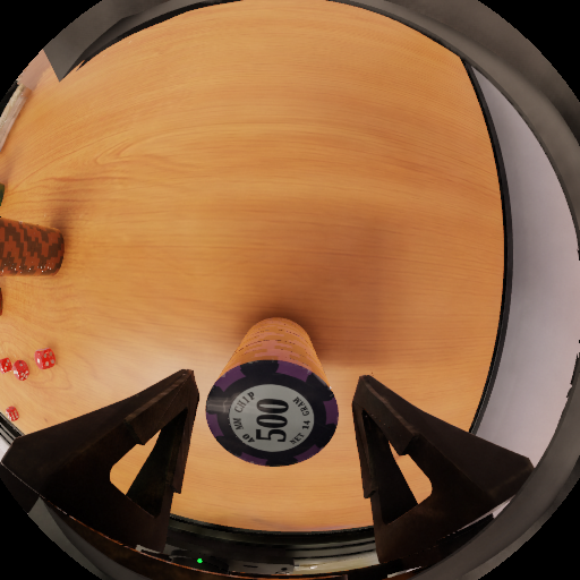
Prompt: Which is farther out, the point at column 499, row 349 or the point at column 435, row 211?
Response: the point at column 499, row 349

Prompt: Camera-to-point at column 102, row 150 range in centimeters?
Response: 12.0 centimetres

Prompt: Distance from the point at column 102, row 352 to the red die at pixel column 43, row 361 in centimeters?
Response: 7.1 centimetres

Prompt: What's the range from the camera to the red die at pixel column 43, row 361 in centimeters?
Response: 11.3 centimetres

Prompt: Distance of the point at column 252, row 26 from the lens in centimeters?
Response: 11.6 centimetres

